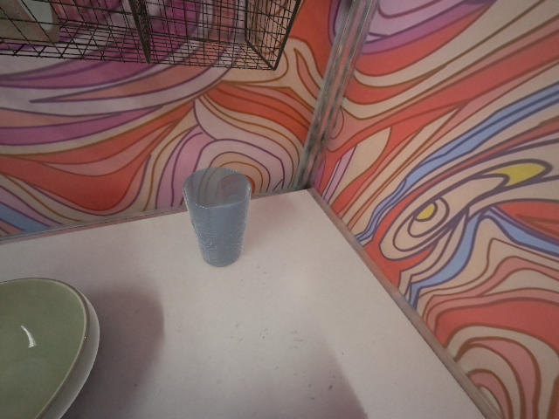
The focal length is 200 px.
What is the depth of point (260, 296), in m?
0.305
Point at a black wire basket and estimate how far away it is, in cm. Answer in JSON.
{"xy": [148, 47], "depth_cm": 19.3}
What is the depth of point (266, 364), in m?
0.248
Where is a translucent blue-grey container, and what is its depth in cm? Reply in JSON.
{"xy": [229, 196], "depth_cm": 31.2}
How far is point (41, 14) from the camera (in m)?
0.167
